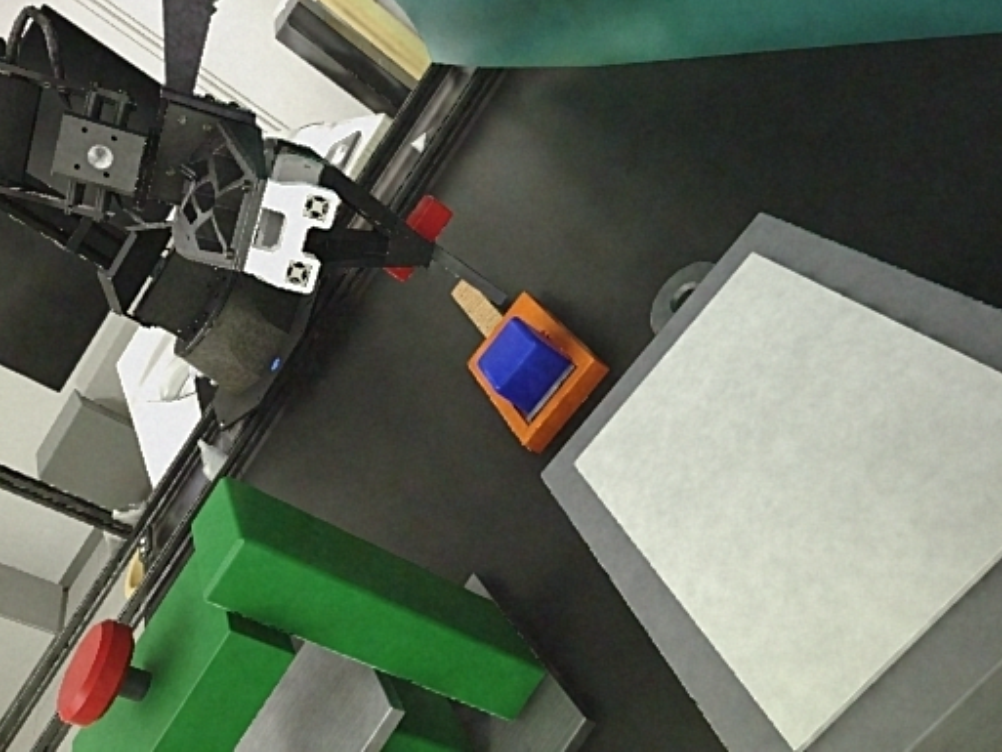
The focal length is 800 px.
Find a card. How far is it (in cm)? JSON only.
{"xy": [891, 446], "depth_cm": 20.8}
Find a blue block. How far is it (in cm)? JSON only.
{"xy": [522, 370], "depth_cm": 45.3}
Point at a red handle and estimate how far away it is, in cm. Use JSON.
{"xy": [426, 217], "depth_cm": 42.4}
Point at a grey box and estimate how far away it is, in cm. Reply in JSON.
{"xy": [940, 319], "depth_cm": 21.7}
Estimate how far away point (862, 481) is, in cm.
20.9
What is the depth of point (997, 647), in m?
0.170
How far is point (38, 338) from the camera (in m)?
1.538
